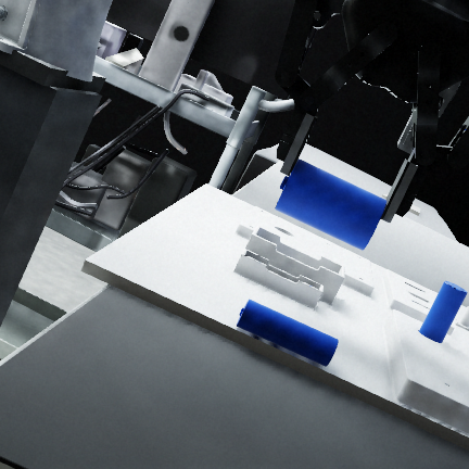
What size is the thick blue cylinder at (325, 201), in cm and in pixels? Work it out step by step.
Real span ≈ 6.2 cm
Edge pixels: (282, 181), (376, 226)
Span in pixels = √((376 − 282)² + (226 − 181)²) = 104 px
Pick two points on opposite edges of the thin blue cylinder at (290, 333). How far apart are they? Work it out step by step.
Real span ≈ 5.0 cm
Edge pixels: (240, 311), (334, 354)
Span in pixels = √((334 − 240)² + (354 − 311)²) = 103 px
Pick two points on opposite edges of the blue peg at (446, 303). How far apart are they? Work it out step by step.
Real span ≈ 3.7 cm
Edge pixels: (429, 338), (456, 285)
Span in pixels = √((456 − 429)² + (338 − 285)²) = 59 px
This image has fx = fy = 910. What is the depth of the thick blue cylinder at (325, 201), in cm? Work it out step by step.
Depth = focal length × real span ÷ span in pixels = 910 × 6.2 ÷ 104 = 54.2 cm
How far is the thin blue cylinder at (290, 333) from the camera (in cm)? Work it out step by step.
Depth = focal length × real span ÷ span in pixels = 910 × 5.0 ÷ 103 = 44.2 cm
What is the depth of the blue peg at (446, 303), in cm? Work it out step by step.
Depth = focal length × real span ÷ span in pixels = 910 × 3.7 ÷ 59 = 57.1 cm
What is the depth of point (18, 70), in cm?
98.2
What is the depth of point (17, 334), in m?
2.216
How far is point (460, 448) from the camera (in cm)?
45.2
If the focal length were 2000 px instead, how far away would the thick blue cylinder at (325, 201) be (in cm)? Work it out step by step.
Depth = focal length × real span ÷ span in pixels = 2000 × 6.2 ÷ 104 = 119.2 cm
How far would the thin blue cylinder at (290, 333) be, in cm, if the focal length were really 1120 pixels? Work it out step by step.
Depth = focal length × real span ÷ span in pixels = 1120 × 5.0 ÷ 103 = 54.4 cm
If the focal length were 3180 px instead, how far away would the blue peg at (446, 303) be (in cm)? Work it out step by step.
Depth = focal length × real span ÷ span in pixels = 3180 × 3.7 ÷ 59 = 199.4 cm
